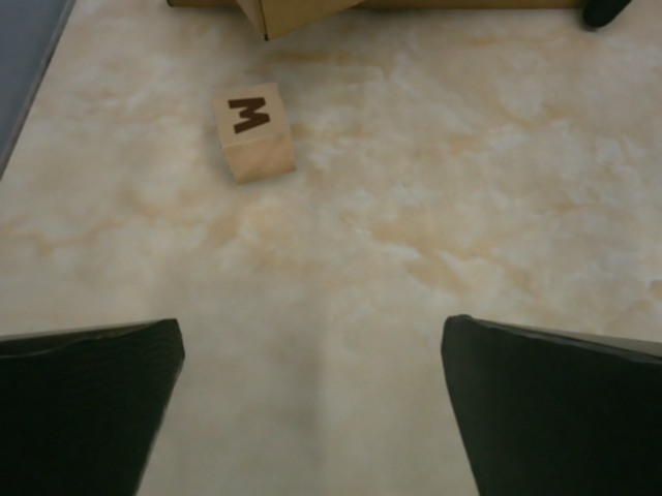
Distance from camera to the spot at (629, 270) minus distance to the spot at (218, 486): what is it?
approx. 3 cm
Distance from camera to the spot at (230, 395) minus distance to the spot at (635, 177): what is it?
approx. -4 cm
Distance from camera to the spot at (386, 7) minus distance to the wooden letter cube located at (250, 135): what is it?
approx. 7 cm
